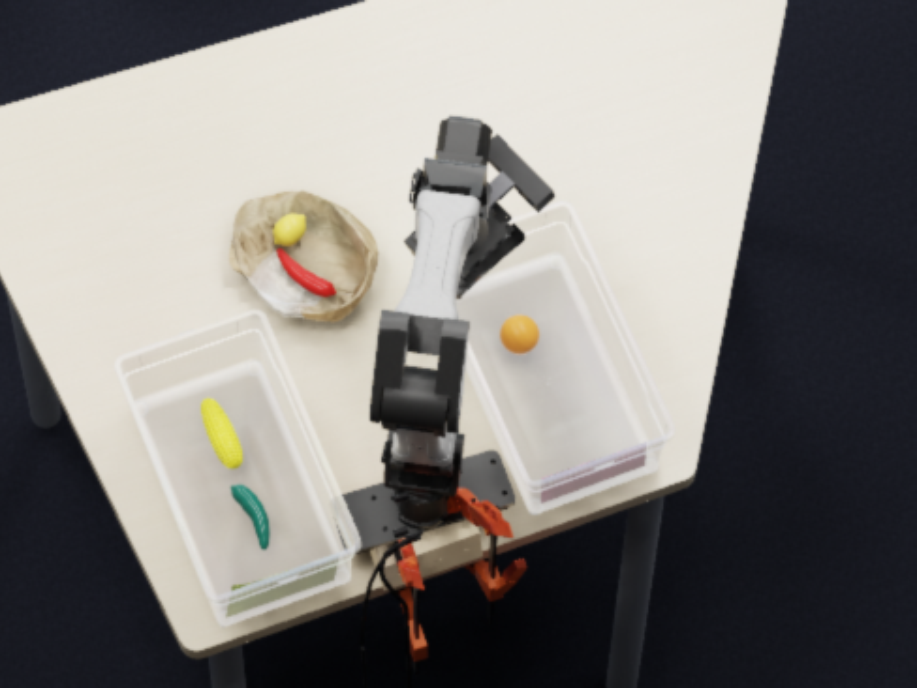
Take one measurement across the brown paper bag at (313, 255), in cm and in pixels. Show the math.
Real span ≈ 17.2 cm
Edges: (231, 244), (377, 265)
Apparent span = √((377 − 231)² + (265 − 244)²) = 148 px
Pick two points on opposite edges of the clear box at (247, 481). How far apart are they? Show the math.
Real span ≈ 32.9 cm
Edges: (187, 331), (296, 601)
Apparent span = √((296 − 187)² + (601 − 331)²) = 291 px
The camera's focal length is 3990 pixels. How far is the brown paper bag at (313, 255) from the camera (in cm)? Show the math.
Distance = focal length × real span ÷ apparent span = 3990 × 17.2 ÷ 148 = 463.7 cm
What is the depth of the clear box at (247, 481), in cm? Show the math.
Distance = focal length × real span ÷ apparent span = 3990 × 32.9 ÷ 291 = 451.1 cm
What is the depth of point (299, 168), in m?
4.65
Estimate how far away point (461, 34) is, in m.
4.72
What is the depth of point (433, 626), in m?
5.21
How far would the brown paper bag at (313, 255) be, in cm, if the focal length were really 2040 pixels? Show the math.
Distance = focal length × real span ÷ apparent span = 2040 × 17.2 ÷ 148 = 237.1 cm
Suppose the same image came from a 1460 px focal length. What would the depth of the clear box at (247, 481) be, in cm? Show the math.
Distance = focal length × real span ÷ apparent span = 1460 × 32.9 ÷ 291 = 165.1 cm
